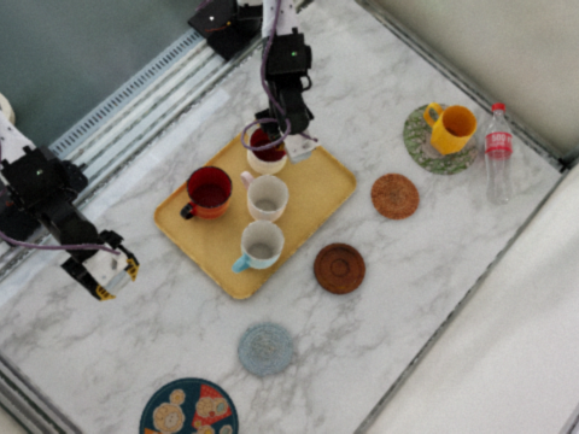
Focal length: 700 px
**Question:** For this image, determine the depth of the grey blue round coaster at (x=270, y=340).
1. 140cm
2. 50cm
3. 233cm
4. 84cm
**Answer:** 1

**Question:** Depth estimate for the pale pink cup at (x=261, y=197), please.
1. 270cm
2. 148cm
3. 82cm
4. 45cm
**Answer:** 2

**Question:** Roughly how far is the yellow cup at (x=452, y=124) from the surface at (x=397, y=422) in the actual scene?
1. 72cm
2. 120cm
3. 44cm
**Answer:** 1

